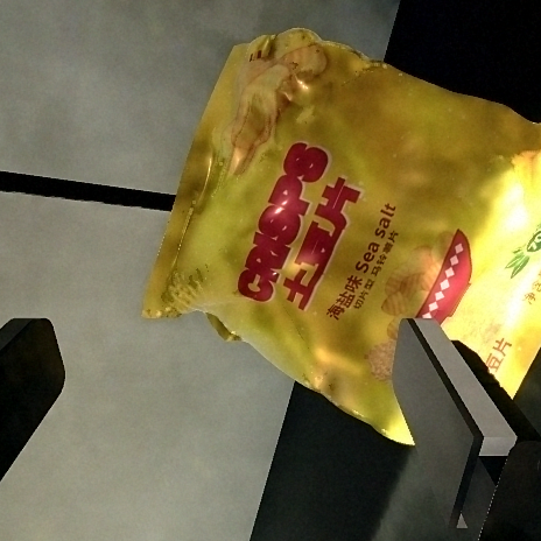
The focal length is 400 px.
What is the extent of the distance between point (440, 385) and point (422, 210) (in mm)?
112

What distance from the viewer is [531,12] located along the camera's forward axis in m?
0.205

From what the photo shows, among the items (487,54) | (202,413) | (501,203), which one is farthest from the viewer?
(202,413)

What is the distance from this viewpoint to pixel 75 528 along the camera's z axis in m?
0.375

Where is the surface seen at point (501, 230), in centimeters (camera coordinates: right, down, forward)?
(10.4, -1.8, 17.8)

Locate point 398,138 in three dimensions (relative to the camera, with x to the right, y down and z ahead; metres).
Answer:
(0.055, -0.057, 0.169)

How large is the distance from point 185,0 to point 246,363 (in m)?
0.288

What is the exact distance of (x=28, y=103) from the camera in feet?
0.766

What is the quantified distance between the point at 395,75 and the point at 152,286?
173 millimetres

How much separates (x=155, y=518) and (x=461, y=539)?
0.309m

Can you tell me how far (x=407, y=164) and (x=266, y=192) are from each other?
6.2 cm

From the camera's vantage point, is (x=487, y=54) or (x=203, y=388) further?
(x=203, y=388)

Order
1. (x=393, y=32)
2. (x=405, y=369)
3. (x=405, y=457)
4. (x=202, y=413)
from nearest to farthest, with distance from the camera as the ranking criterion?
(x=405, y=369) < (x=405, y=457) < (x=393, y=32) < (x=202, y=413)

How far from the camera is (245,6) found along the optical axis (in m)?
0.257

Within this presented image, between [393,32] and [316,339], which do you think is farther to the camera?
[393,32]

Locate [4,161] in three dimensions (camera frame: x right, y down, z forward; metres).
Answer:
(-0.162, -0.066, 0.240)

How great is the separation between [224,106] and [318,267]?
10.0 centimetres

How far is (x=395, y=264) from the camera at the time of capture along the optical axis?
170 millimetres

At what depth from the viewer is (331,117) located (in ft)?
0.557

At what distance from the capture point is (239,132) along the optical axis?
0.623ft

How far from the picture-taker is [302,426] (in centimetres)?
38.7

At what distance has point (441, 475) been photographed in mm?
72

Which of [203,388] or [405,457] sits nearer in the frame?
[405,457]
